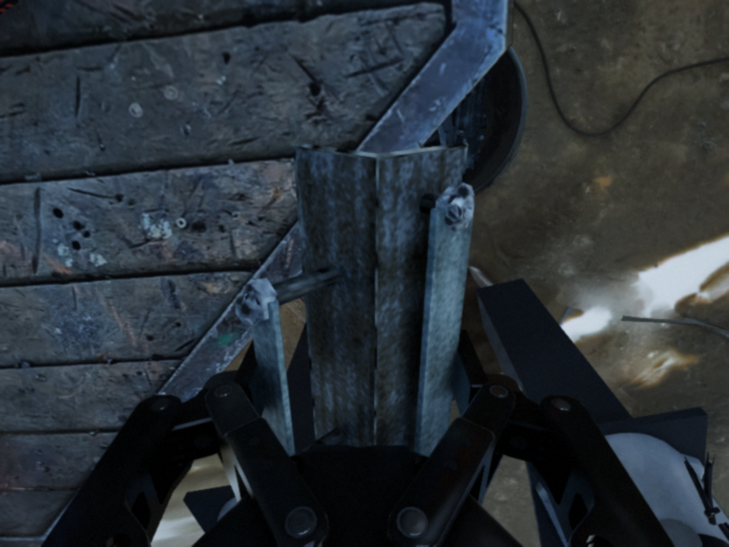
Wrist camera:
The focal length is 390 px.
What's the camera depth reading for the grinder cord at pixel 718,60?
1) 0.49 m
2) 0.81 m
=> 2
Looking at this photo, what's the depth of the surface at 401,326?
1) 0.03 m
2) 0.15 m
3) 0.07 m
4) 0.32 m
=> 2
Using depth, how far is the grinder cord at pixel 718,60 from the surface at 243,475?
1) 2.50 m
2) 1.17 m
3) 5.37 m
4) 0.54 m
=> 2
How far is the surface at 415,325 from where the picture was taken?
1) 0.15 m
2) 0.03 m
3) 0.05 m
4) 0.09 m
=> 1
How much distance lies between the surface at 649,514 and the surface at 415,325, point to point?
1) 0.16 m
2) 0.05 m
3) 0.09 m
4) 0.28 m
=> 3
